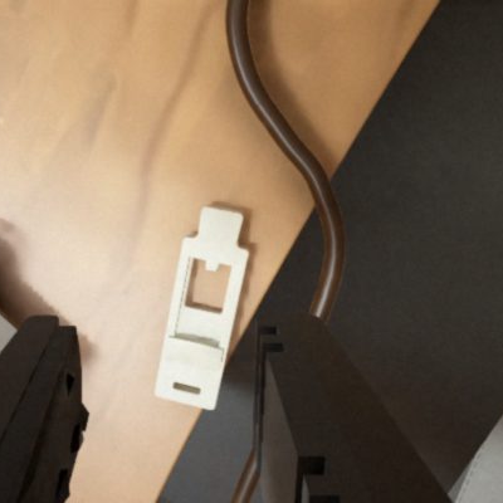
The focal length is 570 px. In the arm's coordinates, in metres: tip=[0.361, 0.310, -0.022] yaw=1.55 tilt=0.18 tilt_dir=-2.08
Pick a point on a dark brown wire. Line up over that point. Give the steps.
Dark brown wire: pixel (326, 294)
Going straight down, the gripper lands at: (211, 281)
Offset right in the picture ≈ 0.021 m
Offset up in the picture ≈ -0.001 m
Picture right, in the arm's axes = (cos(yaw), sin(yaw)) = (cos(1.55), sin(1.55)) = (0.021, 1.000)
Picture up, in the arm's axes = (-sin(yaw), cos(yaw)) = (-1.000, 0.021)
Move = offset right · picture right + offset up · picture up = 0.021 · (0.021, 1.000) + (-0.001) · (-1.000, 0.021) = (0.001, 0.021) m
Goal = tip + move = (0.361, 0.310) + (0.001, 0.021) = (0.362, 0.331) m
Length of the move = √(0.001² + 0.021²) = 0.021 m
Already lined up (within 0.02 m)? 0.021 ≥ 0.02, so no
